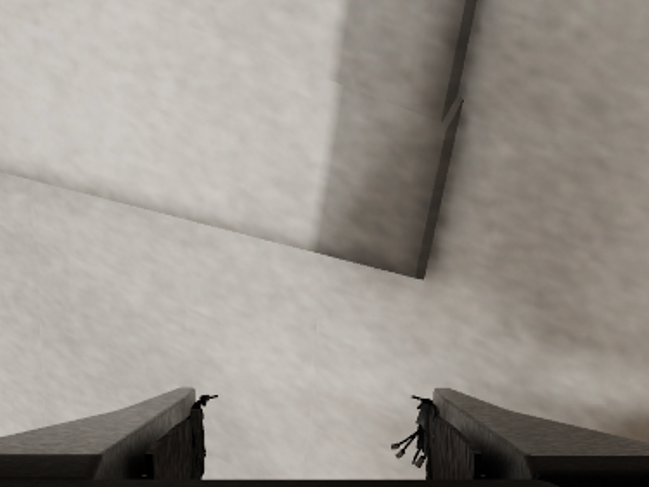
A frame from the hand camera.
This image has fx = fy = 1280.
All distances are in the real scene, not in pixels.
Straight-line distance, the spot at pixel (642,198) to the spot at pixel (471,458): 7.3 cm.
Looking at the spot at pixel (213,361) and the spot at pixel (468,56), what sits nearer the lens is the spot at pixel (468,56).
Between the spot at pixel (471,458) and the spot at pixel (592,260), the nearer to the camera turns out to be the spot at pixel (471,458).
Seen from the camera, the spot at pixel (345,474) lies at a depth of 27.6 cm.
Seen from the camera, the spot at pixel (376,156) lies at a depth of 22.9 cm.
